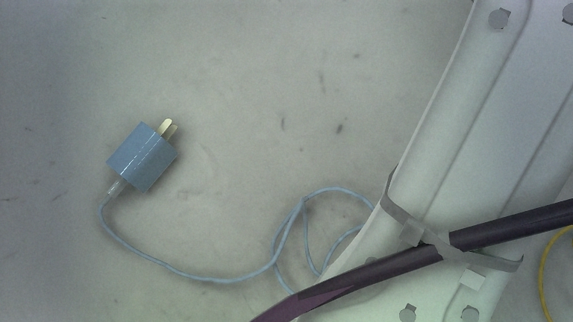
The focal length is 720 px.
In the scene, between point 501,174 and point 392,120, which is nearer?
point 501,174

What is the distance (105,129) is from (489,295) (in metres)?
0.431

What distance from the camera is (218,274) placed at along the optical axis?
564 millimetres

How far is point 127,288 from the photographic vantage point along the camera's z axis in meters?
0.566

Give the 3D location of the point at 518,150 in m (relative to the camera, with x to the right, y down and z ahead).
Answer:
(0.067, -0.003, 0.209)

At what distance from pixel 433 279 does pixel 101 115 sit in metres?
0.427

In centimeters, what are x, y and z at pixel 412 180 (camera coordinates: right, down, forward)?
(3.9, 0.6, 22.3)

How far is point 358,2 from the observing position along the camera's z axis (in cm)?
60.6

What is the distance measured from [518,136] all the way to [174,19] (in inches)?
17.70

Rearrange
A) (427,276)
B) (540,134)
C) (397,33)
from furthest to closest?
(397,33), (427,276), (540,134)

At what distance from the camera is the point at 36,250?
0.576m

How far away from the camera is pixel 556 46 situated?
199 millimetres

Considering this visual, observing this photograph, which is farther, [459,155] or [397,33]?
[397,33]

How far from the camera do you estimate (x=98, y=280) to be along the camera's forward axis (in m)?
0.568

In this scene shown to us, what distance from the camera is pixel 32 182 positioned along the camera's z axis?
1.931 feet

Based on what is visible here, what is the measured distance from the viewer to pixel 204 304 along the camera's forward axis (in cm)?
55.9

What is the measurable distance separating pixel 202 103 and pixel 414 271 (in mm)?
392
